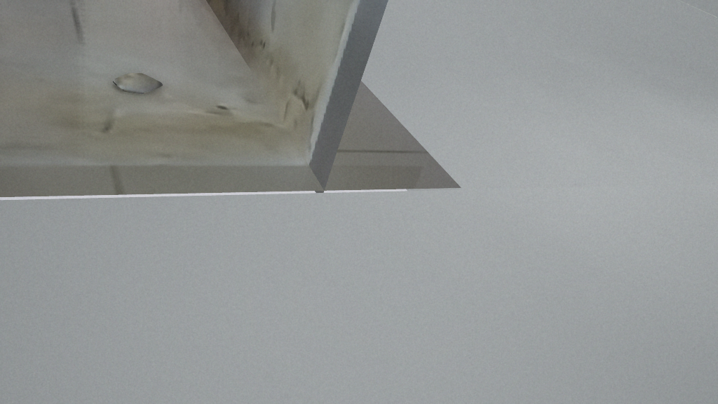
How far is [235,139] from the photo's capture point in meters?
0.462

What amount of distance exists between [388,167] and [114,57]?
267 mm

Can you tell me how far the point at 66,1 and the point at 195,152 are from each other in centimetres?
29.6

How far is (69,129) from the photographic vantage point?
40.7 centimetres

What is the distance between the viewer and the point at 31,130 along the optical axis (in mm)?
393

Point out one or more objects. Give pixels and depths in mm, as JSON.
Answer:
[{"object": "pale flat fragment", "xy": [143, 82], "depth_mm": 485}]

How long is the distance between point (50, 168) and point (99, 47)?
0.206 metres

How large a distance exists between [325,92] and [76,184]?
0.185 meters

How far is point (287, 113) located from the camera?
0.501 m

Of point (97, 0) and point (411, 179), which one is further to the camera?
point (97, 0)

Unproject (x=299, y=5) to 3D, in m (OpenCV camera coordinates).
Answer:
(-0.050, -0.163, 0.480)

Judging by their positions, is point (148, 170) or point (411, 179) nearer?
point (148, 170)

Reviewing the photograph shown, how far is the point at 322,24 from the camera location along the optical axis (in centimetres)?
44.1

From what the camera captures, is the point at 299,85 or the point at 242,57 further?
the point at 242,57

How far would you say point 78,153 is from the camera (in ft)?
1.270

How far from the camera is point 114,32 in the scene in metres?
0.563

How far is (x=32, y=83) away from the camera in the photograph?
44.3cm

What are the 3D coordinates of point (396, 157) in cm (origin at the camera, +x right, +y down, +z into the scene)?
(3.4, -4.0, 51.9)
